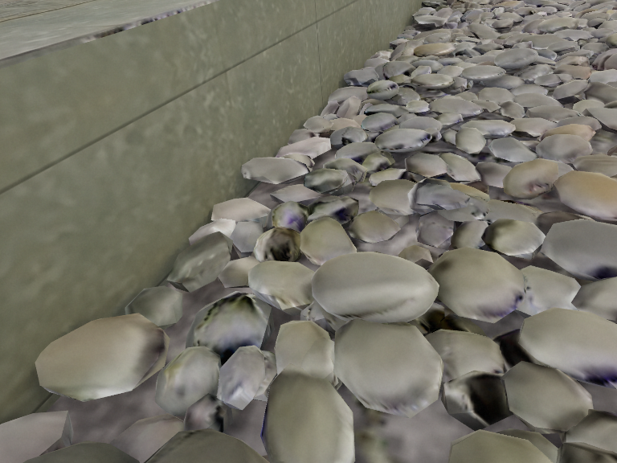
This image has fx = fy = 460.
Depth check: which is nearer the camera, the pebble located at (427,50) or the surface at (386,9)?
pebble located at (427,50)

Give me the range from the camera to the surface at (210,445). I need it in inches. Roughly is fine. Just the number.
5

What's the distance from my viewpoint to the surface at (230,302), in inches? Roughly is fine. Just the number.
8

Check: the surface at (550,323) nearer than 4 inches to camera?
No.

Along the viewing direction, how far away is the surface at (505,333), in inches? Roughly is fine. Just the number.
7

How far does the camera sit from the surface at (84,61), in inches? Roughly is fine. Just the number.
7

What is the depth value of the surface at (65,182), in inches? Roughly is fine. Just the number.
7

